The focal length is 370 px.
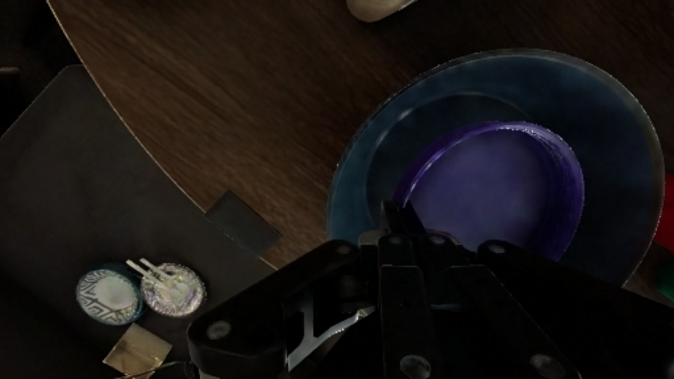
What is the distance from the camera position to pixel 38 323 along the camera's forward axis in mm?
1054

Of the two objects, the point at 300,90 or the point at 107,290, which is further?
the point at 107,290

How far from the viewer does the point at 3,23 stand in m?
1.21

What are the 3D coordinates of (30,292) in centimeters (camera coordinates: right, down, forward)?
(-89.7, 30.3, 107.9)

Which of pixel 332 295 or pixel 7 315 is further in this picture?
pixel 7 315

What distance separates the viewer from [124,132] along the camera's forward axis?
3.006 feet

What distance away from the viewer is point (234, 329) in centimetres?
8.6

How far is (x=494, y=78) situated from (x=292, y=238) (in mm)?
166

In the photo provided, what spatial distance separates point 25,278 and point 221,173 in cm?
118.4

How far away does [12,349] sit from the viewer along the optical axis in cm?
96.2

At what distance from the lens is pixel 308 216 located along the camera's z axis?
10.29 inches

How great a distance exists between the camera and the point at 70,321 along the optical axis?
1.11m

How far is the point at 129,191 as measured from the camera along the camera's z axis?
968 mm

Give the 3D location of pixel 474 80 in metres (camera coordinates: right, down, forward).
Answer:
(0.072, -0.057, 0.193)

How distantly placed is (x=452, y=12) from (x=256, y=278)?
0.96 m

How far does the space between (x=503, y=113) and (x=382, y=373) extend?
202 millimetres

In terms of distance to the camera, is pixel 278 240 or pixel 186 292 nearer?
pixel 278 240
